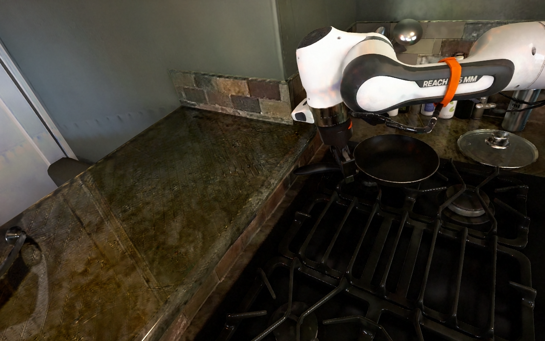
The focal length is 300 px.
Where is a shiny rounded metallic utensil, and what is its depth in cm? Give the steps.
Pixel: (406, 31)
Edge pixels: (393, 29), (422, 35)
Apparent size = √((422 - 393)² + (35 - 29)²) = 30 px
Actual size ≈ 8.7 cm
Distance = focal length × actual size / apparent size = 300 × 8.7 / 30 = 87.0 cm
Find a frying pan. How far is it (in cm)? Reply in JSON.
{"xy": [378, 155], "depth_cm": 81.9}
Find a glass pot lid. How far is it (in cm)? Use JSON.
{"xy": [520, 153], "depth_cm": 80.8}
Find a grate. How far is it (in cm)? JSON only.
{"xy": [466, 329], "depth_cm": 49.1}
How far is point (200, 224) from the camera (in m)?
0.56
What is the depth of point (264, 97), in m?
0.79
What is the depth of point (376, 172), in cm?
76.8
